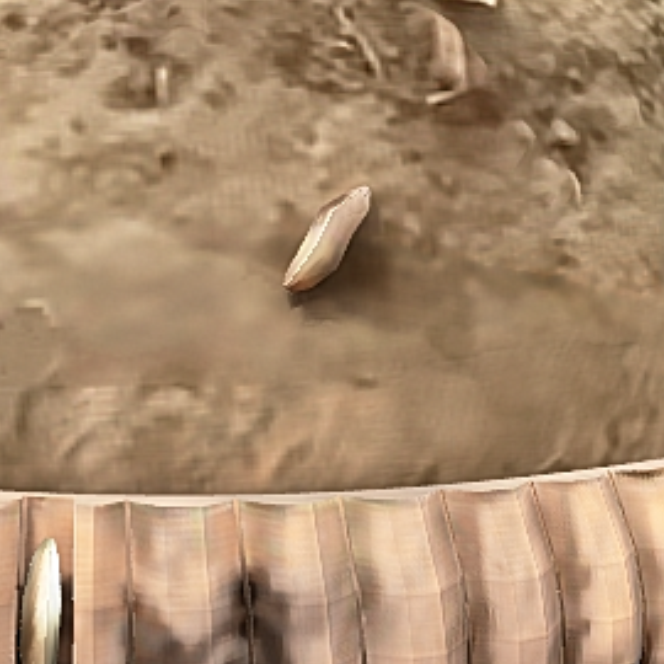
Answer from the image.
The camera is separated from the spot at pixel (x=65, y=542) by 5.3 inches.
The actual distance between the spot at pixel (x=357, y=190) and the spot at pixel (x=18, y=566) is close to 3.9 inches.
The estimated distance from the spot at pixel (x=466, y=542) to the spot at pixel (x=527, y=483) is 0.9 inches.
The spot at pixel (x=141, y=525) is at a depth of 5.4 inches.
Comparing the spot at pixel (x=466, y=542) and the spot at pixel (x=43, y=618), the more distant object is the spot at pixel (x=466, y=542).
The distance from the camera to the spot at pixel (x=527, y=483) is 6.5 inches.
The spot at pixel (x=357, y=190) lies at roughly 6.4 inches from the camera.
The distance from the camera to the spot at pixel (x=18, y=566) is 5.0 inches.
